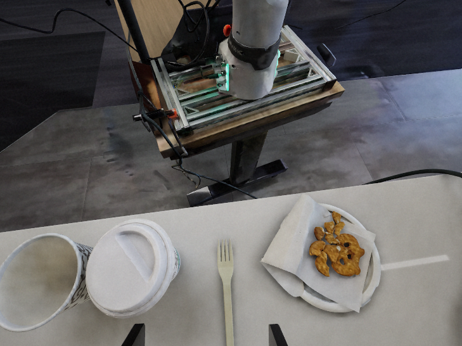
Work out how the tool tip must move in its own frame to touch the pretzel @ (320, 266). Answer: right by 156 mm, down by 15 mm and forward by 147 mm
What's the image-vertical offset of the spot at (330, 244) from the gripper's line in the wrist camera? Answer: up by 9 mm
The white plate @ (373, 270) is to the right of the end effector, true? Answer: yes
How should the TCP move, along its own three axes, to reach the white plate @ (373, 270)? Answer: right by 235 mm, down by 22 mm and forward by 151 mm
